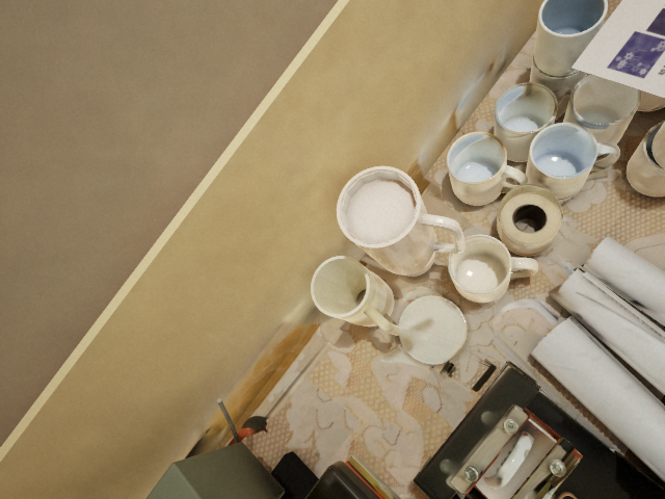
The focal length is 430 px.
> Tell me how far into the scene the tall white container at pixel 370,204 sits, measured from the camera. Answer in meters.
That's 0.516 metres.
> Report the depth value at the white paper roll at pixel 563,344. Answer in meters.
Estimated at 0.551 metres.
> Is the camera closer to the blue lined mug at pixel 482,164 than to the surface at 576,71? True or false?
False.
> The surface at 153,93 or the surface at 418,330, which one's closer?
It looks like the surface at 153,93 is nearer.
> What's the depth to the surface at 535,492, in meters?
Looks like 0.444 metres.
